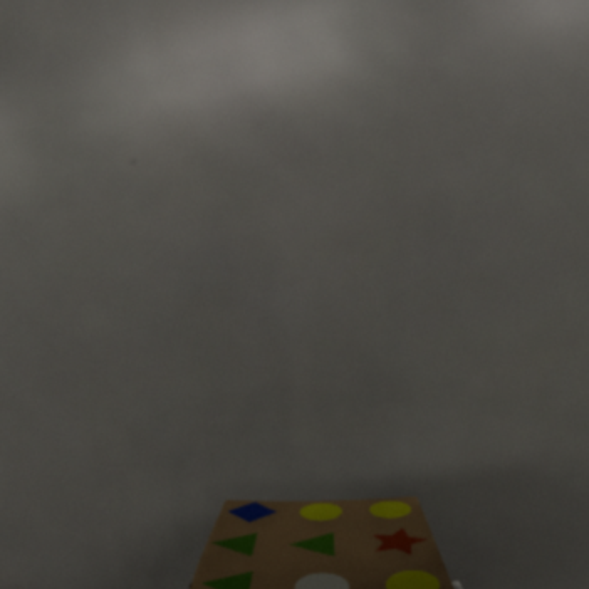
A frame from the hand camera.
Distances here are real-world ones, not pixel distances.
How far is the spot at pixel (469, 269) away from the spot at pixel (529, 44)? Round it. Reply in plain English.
Just about 3 inches.
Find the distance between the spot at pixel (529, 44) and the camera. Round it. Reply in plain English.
7 inches from the camera.
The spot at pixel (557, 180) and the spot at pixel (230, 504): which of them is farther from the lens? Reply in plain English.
The more distant is the spot at pixel (557, 180).
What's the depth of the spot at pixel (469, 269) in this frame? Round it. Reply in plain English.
It's about 7 inches away.
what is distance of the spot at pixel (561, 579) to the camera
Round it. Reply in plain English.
About 7 inches.
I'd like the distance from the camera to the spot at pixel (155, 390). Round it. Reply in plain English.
Somewhere near 7 inches.
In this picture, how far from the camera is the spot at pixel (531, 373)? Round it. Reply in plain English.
Around 7 inches.
